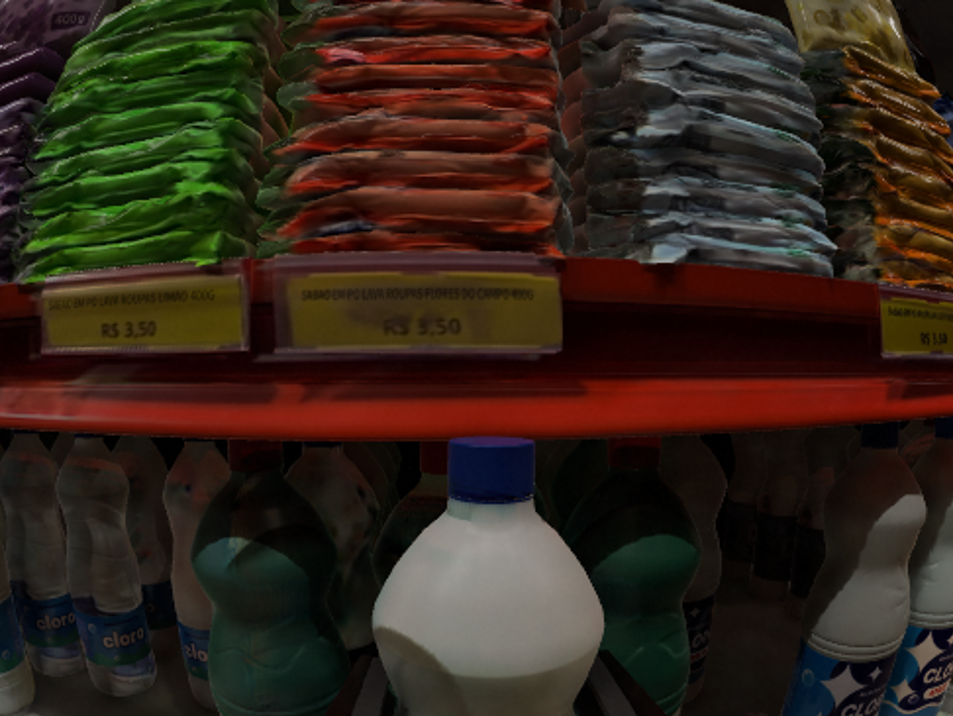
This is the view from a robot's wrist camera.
Report the horizontal and vertical correction that brings the gripper in line with the bleach bottle at <885, 491>.
A: right 24.1 centimeters and up 4.7 centimeters
B: left 24.1 centimeters and down 4.7 centimeters
C: right 24.1 centimeters and down 4.7 centimeters
D: left 24.1 centimeters and up 4.7 centimeters
Answer: A
distance camera the bleach bottle at <885, 491>
A: 220.5 centimeters
B: 103.5 centimeters
C: 22.8 centimeters
D: 48.6 centimeters
Answer: C
How far must you still advance to be level with the bottle at <99, 495>?
A: 17.3 centimeters
B: 9.1 centimeters
C: 2.6 centimeters
D: 4.8 centimeters
Answer: A
Gripper needs to go left or right to reach the bottle at <99, 495>?
A: right
B: left
Answer: B
What vertical correction in the tool frame aligns the tool tip with the bottle at <99, 495>?
A: down 3.0 centimeters
B: up 3.0 centimeters
Answer: B
